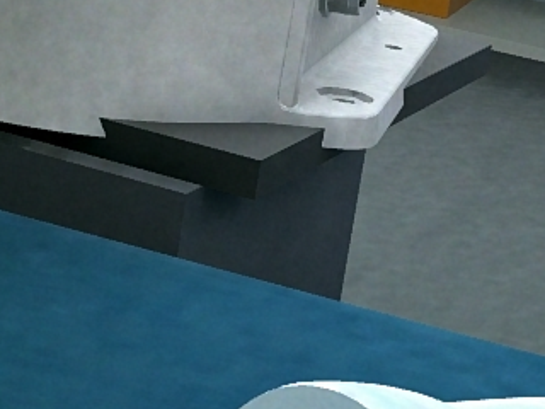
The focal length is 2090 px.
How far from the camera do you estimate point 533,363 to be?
454 mm

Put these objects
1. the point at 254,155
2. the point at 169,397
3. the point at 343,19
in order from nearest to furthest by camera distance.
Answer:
the point at 169,397, the point at 254,155, the point at 343,19

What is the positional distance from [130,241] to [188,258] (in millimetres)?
16

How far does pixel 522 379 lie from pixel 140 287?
8.7cm

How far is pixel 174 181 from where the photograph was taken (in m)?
0.549

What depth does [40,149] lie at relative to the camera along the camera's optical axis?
1.834ft

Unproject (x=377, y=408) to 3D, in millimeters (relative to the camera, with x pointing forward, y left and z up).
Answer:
(267, -13, -26)

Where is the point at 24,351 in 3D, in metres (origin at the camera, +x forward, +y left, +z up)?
(0.418, 0.049, -0.029)

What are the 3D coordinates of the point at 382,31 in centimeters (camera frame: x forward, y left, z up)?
(69.8, -3.7, 5.8)

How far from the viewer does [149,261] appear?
18.91 inches

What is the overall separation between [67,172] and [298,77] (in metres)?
0.072

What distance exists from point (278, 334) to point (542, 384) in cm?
5.7

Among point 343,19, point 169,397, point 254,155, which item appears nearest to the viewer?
point 169,397

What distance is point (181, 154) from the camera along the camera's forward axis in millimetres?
550

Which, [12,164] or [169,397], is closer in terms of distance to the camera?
[169,397]

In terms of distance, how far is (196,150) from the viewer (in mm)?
548

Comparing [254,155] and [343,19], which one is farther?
[343,19]

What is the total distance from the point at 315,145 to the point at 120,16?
66mm

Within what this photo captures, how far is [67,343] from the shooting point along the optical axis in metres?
0.425

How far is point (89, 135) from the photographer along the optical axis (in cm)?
55.9

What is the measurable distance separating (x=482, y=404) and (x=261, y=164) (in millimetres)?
254

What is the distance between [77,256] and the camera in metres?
0.476

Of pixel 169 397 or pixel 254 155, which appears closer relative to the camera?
pixel 169 397
